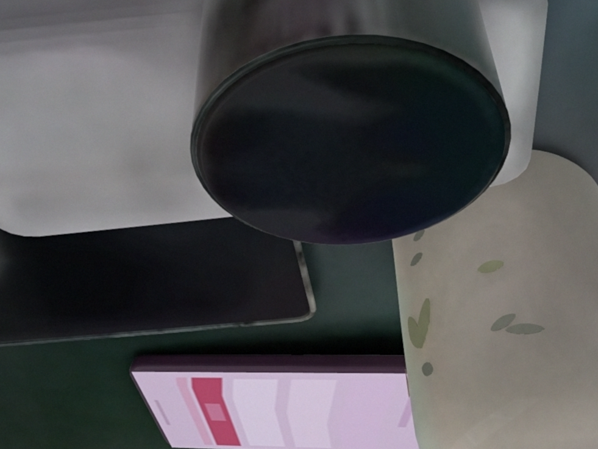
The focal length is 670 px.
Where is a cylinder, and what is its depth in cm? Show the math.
Pixel: (338, 66)
Edge pixels: (195, 93), (502, 93)
Apparent span = 502 − 195 = 307 px
Real span ≈ 5.1 cm
Distance = focal length × real span / apparent span = 670 × 5.1 / 307 = 11.1 cm
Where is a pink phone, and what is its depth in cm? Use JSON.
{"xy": [363, 418], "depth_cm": 30.5}
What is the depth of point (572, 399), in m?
0.156
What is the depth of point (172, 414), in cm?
31.3
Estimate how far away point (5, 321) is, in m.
0.252
